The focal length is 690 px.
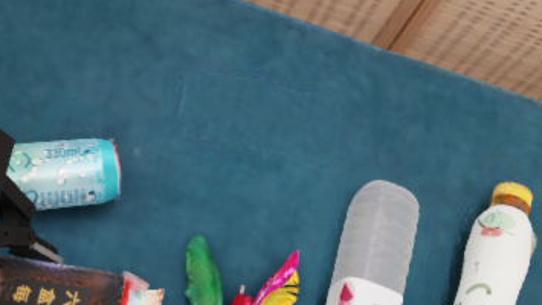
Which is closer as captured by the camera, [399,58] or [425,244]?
[425,244]

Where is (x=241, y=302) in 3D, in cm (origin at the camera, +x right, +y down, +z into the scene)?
(-2.5, 13.2, 60.1)

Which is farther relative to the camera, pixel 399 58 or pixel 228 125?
pixel 399 58

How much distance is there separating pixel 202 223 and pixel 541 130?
0.44 meters

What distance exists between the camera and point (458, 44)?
3.788ft

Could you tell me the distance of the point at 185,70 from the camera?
721mm

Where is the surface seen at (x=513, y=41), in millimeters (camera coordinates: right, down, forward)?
(399, -182, 1132)

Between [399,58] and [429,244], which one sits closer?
[429,244]

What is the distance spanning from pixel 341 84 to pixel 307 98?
0.157 ft

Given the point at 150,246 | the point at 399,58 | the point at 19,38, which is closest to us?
the point at 150,246

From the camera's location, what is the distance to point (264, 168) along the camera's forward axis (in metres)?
0.69

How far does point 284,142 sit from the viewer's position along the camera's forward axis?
0.72 metres

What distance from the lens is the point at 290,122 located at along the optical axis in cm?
72.9

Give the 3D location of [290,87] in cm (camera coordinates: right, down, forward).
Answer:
(2.2, -7.0, 75.1)

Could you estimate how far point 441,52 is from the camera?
1.18 m

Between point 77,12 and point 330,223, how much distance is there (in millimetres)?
333

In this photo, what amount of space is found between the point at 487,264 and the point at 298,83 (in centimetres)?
27.5

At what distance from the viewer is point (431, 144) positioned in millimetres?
771

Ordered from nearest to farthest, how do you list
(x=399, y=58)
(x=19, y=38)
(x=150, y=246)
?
(x=150, y=246) → (x=19, y=38) → (x=399, y=58)

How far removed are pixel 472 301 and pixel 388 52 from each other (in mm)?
318

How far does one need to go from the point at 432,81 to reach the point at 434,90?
0.042 feet

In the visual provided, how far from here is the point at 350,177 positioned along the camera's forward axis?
28.32 inches

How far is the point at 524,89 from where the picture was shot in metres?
1.24
